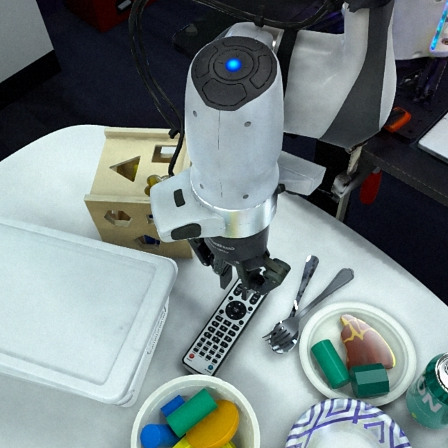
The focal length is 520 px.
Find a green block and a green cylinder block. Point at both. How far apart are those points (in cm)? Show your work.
Green block: pixel (202, 407), depth ≈ 63.8 cm
Green cylinder block: pixel (326, 360), depth ≈ 69.1 cm
Gap in the image plane ≈ 17.0 cm
Depth gap = 69.1 - 63.8 = 5.3 cm
Total distance = √(gap in the image plane² + depth gap²) = √(17.0² + 5.3²) = 17.8 cm
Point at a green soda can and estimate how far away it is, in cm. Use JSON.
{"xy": [438, 388], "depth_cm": 57.7}
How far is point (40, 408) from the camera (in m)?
0.714
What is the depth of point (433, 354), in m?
0.715
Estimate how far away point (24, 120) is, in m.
2.118
